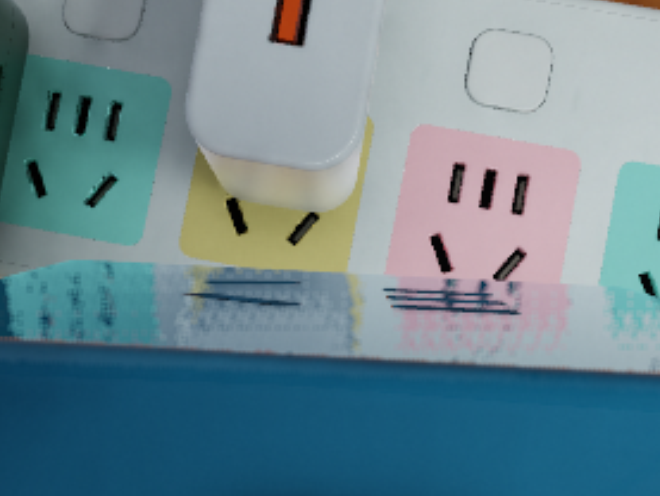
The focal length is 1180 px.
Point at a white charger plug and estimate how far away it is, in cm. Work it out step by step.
Location: (244, 115)
Endpoints: (202, 11), (378, 41)
Apparent size = √((378 − 202)² + (41 − 11)²) = 179 px
Physical size ≈ 2.8 cm
Depth = focal length × physical size ÷ apparent size = 1180 × 2.8 ÷ 179 = 18.5 cm
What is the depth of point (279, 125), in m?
0.18
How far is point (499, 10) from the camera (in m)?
0.24
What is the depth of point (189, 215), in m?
0.24
